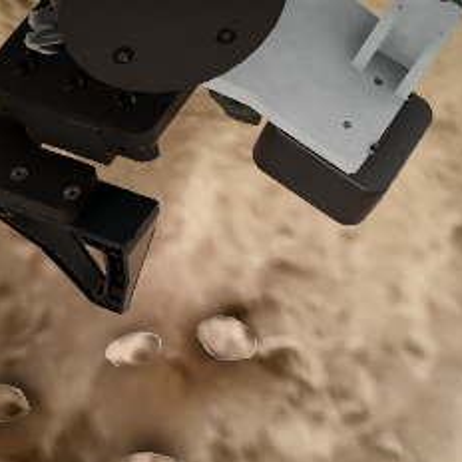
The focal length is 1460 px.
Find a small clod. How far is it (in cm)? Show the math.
Position in the image: (228, 347)
Endpoints: (199, 338), (254, 338)
Apparent size = 254 - 199 = 55 px
Real size ≈ 2.3 cm
Distance from the camera = focal length × real size / apparent size = 1460 × 2.3 / 55 = 61.1 cm
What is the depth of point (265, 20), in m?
0.359
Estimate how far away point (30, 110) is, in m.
0.457
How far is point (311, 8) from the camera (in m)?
0.446
